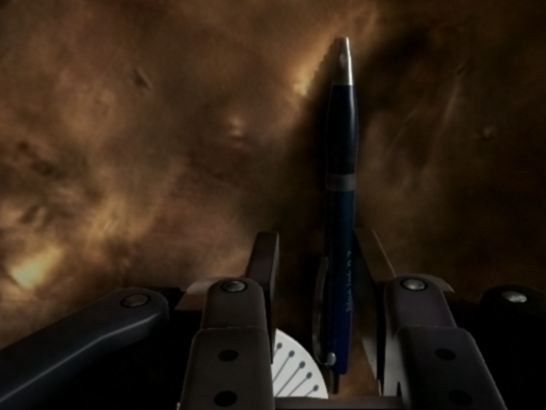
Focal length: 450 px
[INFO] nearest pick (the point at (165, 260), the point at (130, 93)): the point at (130, 93)
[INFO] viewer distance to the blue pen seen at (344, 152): 15.2 centimetres
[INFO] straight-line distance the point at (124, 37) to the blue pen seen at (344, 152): 7.5 centimetres
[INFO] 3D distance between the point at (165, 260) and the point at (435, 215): 10.1 centimetres
